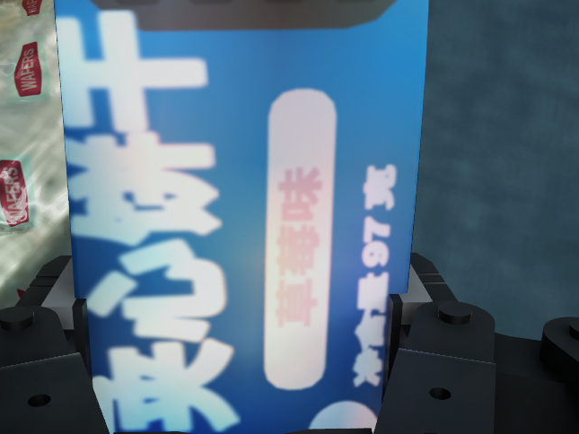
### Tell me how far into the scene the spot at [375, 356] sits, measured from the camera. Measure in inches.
5.0 in or so.

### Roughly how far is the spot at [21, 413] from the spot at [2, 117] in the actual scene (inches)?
They're about 8.0 in apart.

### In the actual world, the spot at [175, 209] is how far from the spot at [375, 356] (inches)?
I get 1.7 in.

